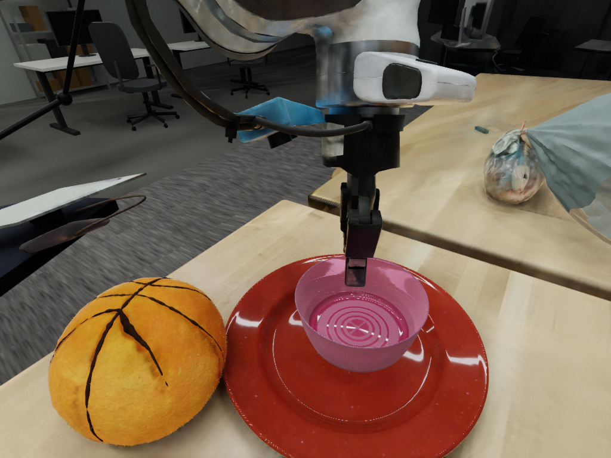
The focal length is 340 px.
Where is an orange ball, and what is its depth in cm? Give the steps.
Location: (160, 337)
Opposite edges: (94, 298), (182, 425)
Size in pixels = sqrt((182 - 94)**2 + (425 - 298)**2) = 155 px
True size ~ 12.5 cm
Depth = focal length * true size / size in pixels = 340 * 12.5 / 155 = 27.4 cm
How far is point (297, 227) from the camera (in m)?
0.56
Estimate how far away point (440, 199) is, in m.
0.63
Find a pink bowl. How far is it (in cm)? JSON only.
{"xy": [330, 309], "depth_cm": 35.3}
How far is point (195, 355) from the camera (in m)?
0.27
